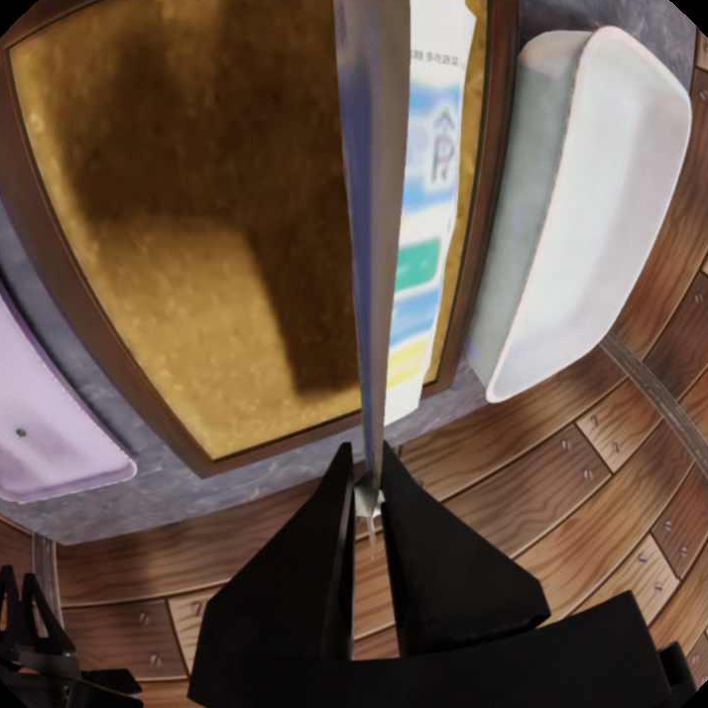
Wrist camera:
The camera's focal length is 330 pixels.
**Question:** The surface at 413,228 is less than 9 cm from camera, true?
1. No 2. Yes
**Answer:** 1. No

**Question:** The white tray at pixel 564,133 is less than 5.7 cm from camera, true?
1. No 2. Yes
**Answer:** 1. No

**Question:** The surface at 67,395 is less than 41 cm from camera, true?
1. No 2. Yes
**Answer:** 2. Yes

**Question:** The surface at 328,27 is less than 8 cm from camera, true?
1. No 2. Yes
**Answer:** 1. No

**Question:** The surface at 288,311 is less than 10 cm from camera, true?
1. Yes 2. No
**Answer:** 2. No

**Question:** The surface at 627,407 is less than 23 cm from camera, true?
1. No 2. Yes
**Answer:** 1. No

